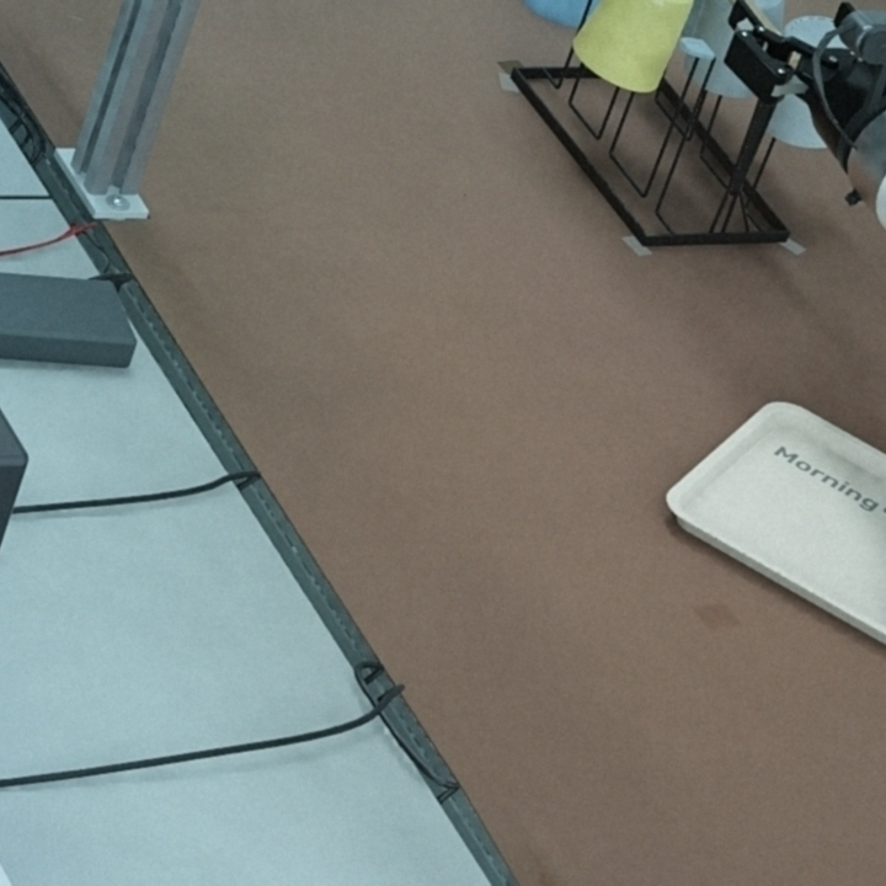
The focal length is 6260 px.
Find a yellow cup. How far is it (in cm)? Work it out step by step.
Position in the image: (644, 31)
Endpoints: (591, 14), (672, 50)
Span in pixels = sqrt((672 - 591)**2 + (50 - 14)**2) = 89 px
Actual span ~ 6.9 cm
Distance = focal length * actual span / span in pixels = 6260 * 6.9 / 89 = 485.3 cm
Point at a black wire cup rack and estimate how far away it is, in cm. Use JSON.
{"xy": [753, 132], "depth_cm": 476.6}
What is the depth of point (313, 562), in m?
4.347
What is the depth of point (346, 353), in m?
4.525
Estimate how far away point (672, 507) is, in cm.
446.5
